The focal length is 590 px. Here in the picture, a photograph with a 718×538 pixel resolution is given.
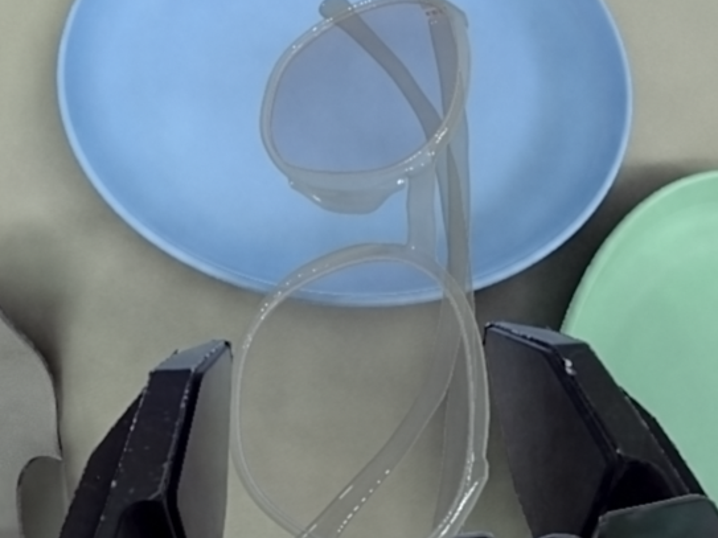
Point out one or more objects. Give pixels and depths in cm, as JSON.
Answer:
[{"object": "clear glasses", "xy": [378, 446], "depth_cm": 9.2}]

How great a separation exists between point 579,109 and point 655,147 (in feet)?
0.13

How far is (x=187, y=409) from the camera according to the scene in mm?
71

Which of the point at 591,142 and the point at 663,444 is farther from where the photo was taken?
the point at 591,142

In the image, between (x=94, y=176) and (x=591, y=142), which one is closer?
(x=94, y=176)

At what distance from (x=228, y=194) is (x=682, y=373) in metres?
0.16

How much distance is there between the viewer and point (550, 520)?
0.253ft

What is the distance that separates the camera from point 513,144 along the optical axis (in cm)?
19.2

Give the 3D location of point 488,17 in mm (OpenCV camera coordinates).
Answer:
(51, -96, 211)

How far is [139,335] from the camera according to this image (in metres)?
0.17

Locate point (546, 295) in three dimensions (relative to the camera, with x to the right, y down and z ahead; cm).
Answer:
(5.9, 0.8, 18.2)

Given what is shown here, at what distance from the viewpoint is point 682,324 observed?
178 millimetres

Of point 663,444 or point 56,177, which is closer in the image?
point 663,444

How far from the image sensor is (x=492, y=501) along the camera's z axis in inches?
6.31

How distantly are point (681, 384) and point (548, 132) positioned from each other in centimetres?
9.4

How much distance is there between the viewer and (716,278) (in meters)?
0.18

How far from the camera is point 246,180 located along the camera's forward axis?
7.07 inches

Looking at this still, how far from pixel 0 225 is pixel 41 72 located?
64 mm
